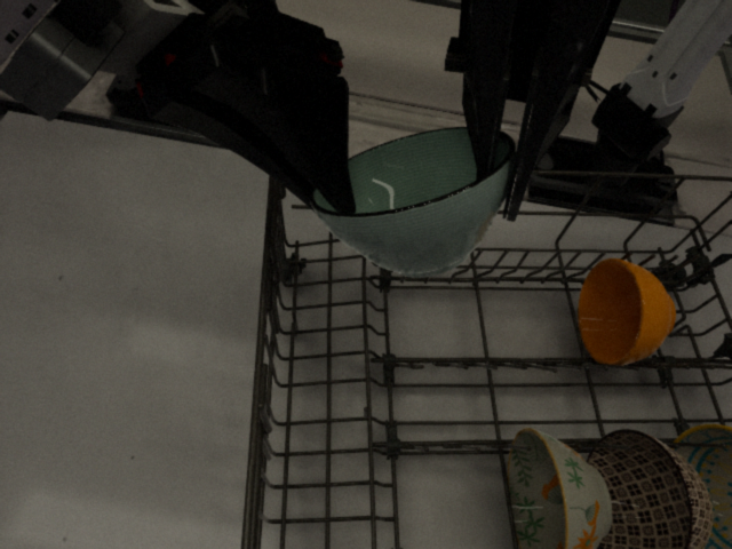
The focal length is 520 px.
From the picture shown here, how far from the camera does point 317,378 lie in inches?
22.76

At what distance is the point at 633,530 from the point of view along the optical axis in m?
0.47

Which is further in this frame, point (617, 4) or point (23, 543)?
point (23, 543)

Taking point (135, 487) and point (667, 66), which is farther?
point (667, 66)

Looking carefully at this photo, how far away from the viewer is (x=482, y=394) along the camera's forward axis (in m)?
0.58

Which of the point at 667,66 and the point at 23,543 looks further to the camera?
the point at 667,66

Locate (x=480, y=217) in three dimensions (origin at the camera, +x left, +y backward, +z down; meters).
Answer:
(-0.056, -0.253, -0.028)

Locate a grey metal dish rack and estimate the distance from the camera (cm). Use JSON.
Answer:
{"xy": [669, 280], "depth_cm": 61.7}

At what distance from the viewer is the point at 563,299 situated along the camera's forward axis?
2.140 ft

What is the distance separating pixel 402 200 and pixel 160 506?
0.39 m

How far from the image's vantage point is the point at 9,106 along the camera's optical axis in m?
0.78

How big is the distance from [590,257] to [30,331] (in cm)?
69.0

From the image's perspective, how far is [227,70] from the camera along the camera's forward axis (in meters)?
0.23

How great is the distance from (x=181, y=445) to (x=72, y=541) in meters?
0.12

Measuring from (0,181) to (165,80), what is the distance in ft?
1.92

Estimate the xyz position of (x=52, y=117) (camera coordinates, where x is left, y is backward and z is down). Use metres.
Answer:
(0.135, -0.222, -0.067)

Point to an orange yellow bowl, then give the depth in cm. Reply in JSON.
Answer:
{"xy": [607, 327], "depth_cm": 58.2}

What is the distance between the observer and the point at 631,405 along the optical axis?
0.59 m

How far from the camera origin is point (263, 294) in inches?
13.74
